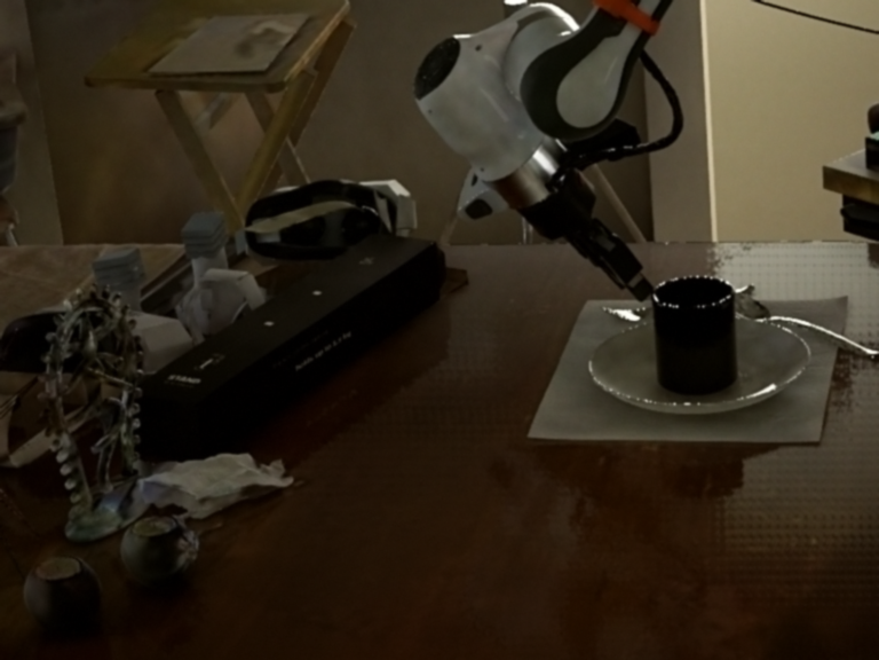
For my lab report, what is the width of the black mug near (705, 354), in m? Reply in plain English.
Something like 0.08 metres.
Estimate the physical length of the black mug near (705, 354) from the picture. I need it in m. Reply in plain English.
I'd put the black mug near (705, 354) at 0.12 metres.
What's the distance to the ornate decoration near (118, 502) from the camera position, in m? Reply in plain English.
It's 2.38 metres away.
